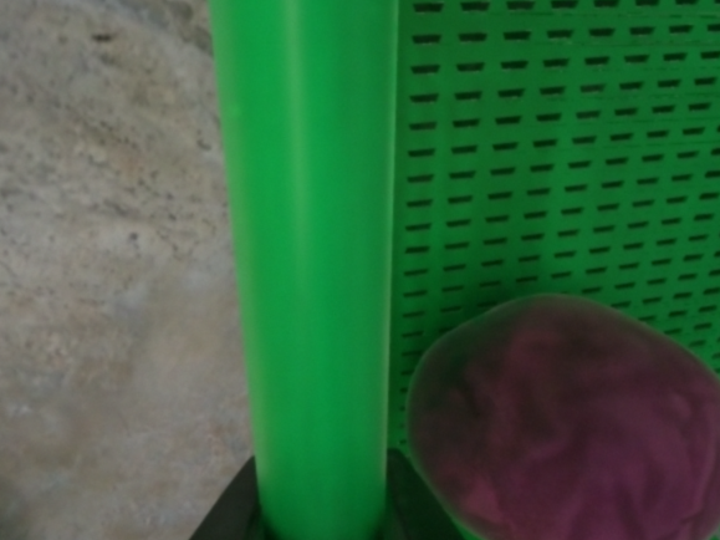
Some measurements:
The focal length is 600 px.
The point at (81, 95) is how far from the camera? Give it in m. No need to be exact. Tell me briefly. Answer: Depth: 0.14 m.
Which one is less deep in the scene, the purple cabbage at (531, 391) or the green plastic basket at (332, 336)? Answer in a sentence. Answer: The green plastic basket is in front.
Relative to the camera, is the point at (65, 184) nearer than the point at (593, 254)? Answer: Yes.
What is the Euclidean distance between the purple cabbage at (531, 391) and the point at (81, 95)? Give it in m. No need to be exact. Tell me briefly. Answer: Just about 0.12 m.
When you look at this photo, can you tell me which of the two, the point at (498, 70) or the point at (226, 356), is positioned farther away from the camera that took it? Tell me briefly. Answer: Farther: the point at (226, 356)
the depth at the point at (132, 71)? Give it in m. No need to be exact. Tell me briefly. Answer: Estimated at 0.14 m.
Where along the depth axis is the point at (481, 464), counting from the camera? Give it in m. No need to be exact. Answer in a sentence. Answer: It's 0.13 m away.
